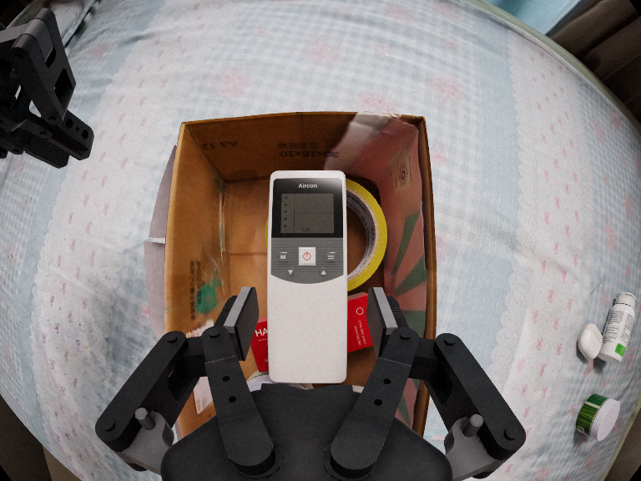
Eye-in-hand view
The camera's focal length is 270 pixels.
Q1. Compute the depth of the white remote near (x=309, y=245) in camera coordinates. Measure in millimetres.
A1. About 181 mm from the camera.

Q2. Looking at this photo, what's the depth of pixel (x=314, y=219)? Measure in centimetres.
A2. Somewhere near 18.3 cm.

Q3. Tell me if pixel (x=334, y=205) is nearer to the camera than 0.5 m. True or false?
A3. true

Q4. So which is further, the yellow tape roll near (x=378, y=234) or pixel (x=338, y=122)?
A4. The yellow tape roll near (x=378, y=234), I'd say.

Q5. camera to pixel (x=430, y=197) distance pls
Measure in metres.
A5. That's 0.151 m.

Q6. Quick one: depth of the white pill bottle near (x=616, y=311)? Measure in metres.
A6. 0.213 m from the camera.

